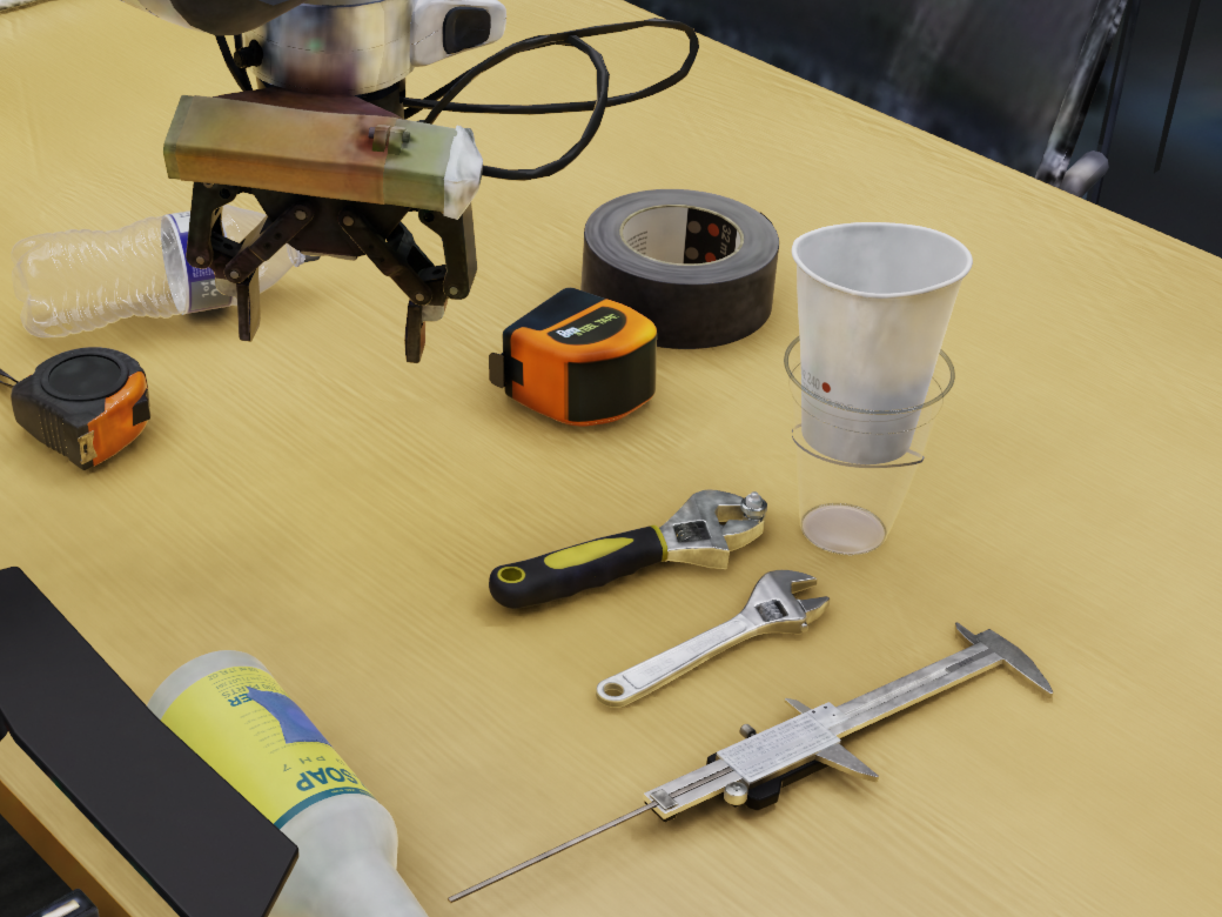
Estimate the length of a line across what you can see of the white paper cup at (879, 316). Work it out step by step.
True span ≈ 7.7 cm
Edges: (798, 316), (950, 316)
Apparent span = 950 − 798 = 152 px
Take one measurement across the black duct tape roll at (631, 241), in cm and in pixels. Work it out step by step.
True span ≈ 12.4 cm
Edges: (582, 263), (775, 275)
Apparent span = √((775 − 582)² + (275 − 263)²) = 193 px
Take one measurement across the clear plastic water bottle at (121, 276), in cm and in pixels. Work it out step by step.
True span ≈ 5.6 cm
Edges: (113, 230), (129, 317)
Apparent span = √((129 − 113)² + (317 − 230)²) = 88 px
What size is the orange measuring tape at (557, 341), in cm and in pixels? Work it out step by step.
True span ≈ 9.9 cm
Edges: (508, 326), (655, 391)
Apparent span = √((655 − 508)² + (391 − 326)²) = 161 px
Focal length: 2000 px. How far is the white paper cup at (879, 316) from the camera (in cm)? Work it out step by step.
Depth = focal length × true span / apparent span = 2000 × 7.7 / 152 = 101.3 cm
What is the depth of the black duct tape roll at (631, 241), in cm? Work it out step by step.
Depth = focal length × true span / apparent span = 2000 × 12.4 / 193 = 128.5 cm
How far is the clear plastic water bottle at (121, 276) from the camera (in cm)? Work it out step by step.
Depth = focal length × true span / apparent span = 2000 × 5.6 / 88 = 127.3 cm
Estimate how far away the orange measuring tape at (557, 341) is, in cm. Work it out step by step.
Depth = focal length × true span / apparent span = 2000 × 9.9 / 161 = 123.0 cm
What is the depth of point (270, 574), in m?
1.088
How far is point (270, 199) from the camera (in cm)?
103.5
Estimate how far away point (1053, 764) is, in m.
0.974
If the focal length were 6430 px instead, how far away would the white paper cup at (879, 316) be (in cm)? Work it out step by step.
Depth = focal length × true span / apparent span = 6430 × 7.7 / 152 = 325.7 cm
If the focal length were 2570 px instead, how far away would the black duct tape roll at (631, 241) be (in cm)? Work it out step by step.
Depth = focal length × true span / apparent span = 2570 × 12.4 / 193 = 165.1 cm
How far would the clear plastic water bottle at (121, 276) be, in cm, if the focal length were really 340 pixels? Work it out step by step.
Depth = focal length × true span / apparent span = 340 × 5.6 / 88 = 21.6 cm
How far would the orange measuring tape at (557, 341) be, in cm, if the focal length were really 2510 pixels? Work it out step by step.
Depth = focal length × true span / apparent span = 2510 × 9.9 / 161 = 154.3 cm
